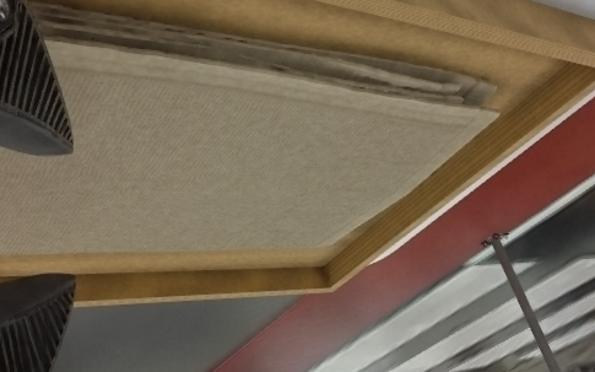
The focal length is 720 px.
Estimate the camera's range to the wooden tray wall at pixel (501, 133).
I'd say 39.7 centimeters.
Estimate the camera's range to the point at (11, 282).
I'd say 18.2 centimeters.
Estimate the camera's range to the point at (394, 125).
I'd say 33.1 centimeters.
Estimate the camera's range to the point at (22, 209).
I'd say 30.8 centimeters.
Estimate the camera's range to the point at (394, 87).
I'd say 31.3 centimeters.
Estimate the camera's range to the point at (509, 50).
I'd say 33.9 centimeters.
